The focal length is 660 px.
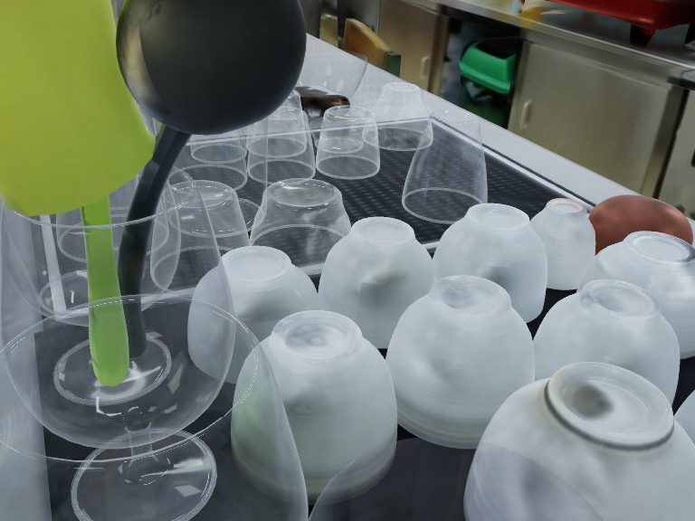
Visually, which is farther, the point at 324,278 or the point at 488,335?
the point at 324,278

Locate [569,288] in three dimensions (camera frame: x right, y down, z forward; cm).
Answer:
(15.1, 1.9, 45.1)

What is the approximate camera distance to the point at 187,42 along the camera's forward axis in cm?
14.1

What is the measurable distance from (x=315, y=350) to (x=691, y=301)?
229 mm

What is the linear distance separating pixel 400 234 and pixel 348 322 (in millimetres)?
108

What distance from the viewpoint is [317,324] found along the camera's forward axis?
0.985 ft

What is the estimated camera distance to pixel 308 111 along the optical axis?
0.784m

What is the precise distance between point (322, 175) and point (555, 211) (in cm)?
24.1

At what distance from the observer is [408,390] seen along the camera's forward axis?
317 mm

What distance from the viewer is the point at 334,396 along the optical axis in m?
0.272

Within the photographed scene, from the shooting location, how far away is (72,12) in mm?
152

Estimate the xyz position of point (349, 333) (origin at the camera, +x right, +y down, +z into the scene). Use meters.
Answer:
(0.001, 0.032, 0.291)

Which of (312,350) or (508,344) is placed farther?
(508,344)

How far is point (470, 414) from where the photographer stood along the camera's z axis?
1.008ft

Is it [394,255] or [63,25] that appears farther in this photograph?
[394,255]

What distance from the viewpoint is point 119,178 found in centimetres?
17.5

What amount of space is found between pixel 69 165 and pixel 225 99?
0.152ft
